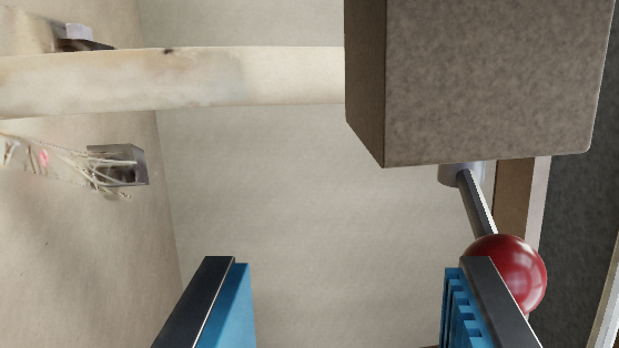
Q: At what distance from the camera does the spot at pixel (448, 316) appear in centimetres?
A: 8.7
Q: Report the depth value at the spot at pixel (513, 317). Measure in centimetres.
A: 7.3
Q: Could you estimate how far the spot at pixel (523, 80) is from the camera in centimetres?
A: 19.6
